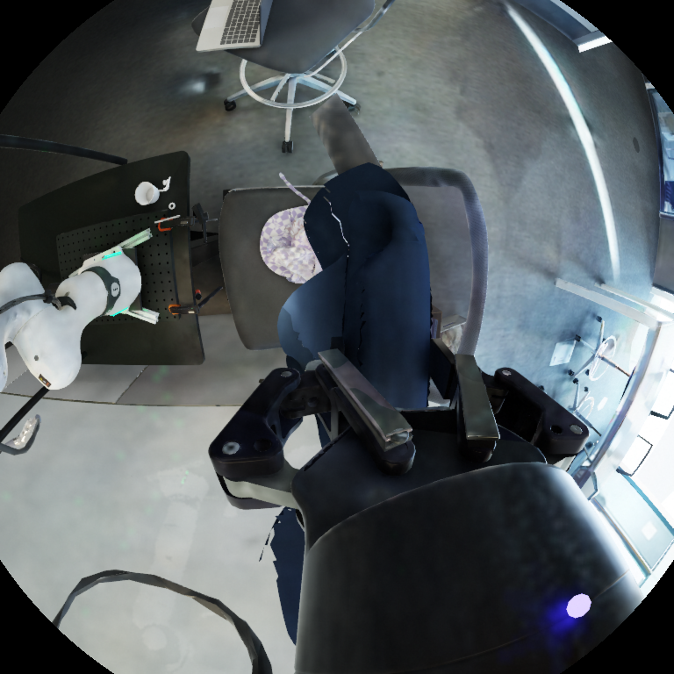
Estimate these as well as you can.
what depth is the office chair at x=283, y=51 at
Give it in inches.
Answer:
19.3 inches
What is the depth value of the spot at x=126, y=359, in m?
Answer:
0.715 metres
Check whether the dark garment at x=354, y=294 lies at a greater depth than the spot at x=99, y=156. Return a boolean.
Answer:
False
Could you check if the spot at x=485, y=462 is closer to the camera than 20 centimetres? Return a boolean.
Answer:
True
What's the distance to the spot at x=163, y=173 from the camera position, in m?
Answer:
0.531 metres
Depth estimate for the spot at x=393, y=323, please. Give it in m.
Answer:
0.147 metres
